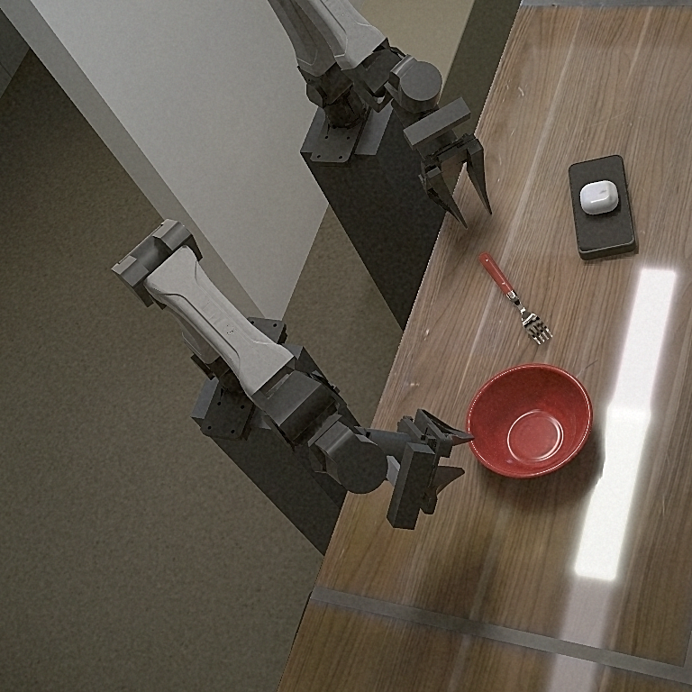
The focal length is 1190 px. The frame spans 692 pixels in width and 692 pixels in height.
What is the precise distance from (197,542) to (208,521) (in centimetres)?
5.5

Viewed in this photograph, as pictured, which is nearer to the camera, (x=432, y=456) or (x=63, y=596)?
(x=432, y=456)

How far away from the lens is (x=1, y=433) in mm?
3060

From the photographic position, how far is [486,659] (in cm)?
141.8

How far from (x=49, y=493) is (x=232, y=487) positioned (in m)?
0.50

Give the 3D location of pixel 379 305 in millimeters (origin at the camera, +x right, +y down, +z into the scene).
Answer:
(81, -97, 2856)

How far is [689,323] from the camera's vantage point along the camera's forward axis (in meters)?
1.56

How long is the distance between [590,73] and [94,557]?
161.9 centimetres

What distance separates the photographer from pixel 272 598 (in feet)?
8.36

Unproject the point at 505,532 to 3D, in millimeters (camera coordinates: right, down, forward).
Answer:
(201, 235, 1493)

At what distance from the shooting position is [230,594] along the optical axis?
2.59 m

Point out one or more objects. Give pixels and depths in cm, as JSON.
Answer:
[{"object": "fork", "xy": [493, 268], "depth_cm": 169.7}, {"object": "red bowl", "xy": [537, 430], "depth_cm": 154.7}]

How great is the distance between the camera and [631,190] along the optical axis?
1.70 m

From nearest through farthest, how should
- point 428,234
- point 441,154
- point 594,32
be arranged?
point 441,154
point 594,32
point 428,234

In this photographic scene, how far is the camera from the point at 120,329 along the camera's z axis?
310.7cm

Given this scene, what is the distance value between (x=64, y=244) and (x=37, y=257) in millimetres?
87

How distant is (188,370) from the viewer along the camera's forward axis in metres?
2.96

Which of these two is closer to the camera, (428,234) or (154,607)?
(428,234)
